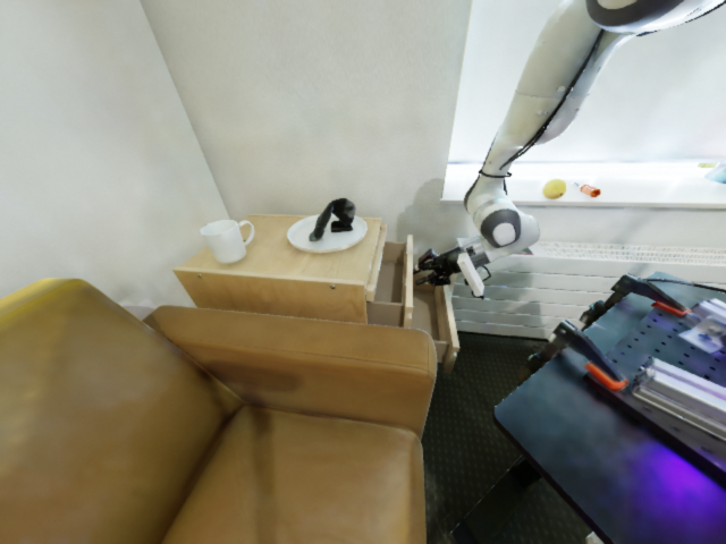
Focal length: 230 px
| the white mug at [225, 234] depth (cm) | 59.7 |
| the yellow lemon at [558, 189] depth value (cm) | 78.2 |
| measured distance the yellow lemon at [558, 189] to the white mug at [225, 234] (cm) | 105.1 |
